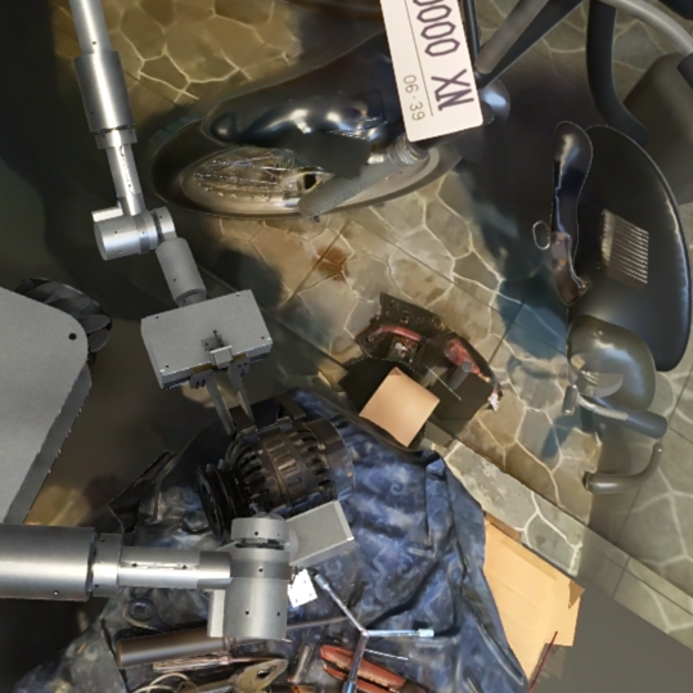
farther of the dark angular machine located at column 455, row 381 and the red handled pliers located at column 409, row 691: dark angular machine
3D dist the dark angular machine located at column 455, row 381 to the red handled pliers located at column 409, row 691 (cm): 75
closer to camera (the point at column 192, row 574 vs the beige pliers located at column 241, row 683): point at column 192, row 574
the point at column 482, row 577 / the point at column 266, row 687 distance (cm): 30
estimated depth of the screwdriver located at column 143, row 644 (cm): 100
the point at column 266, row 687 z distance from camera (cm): 104
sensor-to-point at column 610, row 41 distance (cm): 150
